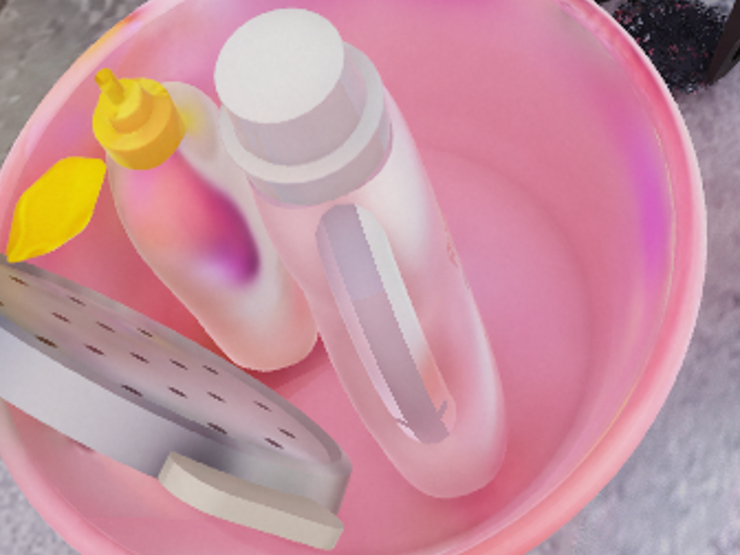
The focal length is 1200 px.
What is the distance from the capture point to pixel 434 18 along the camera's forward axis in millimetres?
635

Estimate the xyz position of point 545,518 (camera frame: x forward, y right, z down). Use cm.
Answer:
(47.5, 6.9, 9.5)

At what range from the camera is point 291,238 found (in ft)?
1.465

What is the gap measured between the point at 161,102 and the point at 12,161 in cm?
14.2

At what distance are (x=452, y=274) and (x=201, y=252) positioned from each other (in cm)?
11.1

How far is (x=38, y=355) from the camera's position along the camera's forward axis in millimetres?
374

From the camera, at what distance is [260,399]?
0.523 m

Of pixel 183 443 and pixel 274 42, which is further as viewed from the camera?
pixel 274 42

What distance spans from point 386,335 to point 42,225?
166 mm

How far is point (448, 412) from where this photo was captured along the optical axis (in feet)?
1.647

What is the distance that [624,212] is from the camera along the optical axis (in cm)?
59.0

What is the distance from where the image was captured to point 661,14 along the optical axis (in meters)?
0.680

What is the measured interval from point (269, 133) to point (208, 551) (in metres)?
0.241

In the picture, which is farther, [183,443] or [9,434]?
[9,434]

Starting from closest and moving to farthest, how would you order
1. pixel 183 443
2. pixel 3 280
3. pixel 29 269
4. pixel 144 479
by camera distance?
pixel 183 443
pixel 3 280
pixel 29 269
pixel 144 479

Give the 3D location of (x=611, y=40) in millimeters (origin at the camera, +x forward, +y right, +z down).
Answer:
(558, 110, -108)

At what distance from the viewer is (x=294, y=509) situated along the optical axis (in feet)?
1.275
